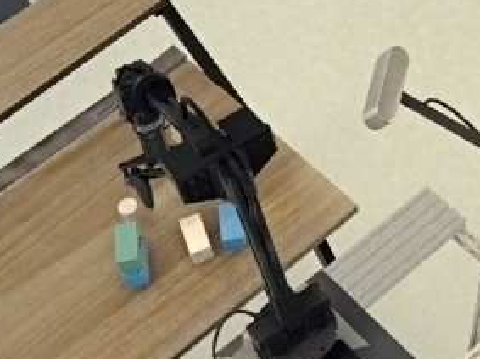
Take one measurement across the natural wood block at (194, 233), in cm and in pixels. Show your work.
Actual size ≈ 6.6 cm
Endpoints: (189, 216), (204, 260)
Size in pixels = √((204 − 189)² + (260 − 216)²) = 46 px
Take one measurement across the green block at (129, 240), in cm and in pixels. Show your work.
Actual size ≈ 6.9 cm
Endpoints: (129, 221), (129, 272)
Size in pixels = 272 − 221 = 51 px
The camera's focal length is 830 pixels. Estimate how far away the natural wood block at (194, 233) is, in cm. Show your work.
Distance from the camera = focal length × actual size / size in pixels = 830 × 6.6 / 46 = 119.1 cm
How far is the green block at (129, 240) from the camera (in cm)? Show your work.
Distance from the camera = focal length × actual size / size in pixels = 830 × 6.9 / 51 = 112.3 cm
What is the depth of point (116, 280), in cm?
115.3
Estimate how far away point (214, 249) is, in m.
1.159
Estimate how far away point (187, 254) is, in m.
1.160
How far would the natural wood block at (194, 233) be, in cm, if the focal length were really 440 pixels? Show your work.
Distance from the camera = focal length × actual size / size in pixels = 440 × 6.6 / 46 = 63.1 cm
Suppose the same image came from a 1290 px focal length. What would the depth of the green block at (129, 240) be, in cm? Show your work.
Distance from the camera = focal length × actual size / size in pixels = 1290 × 6.9 / 51 = 174.5 cm
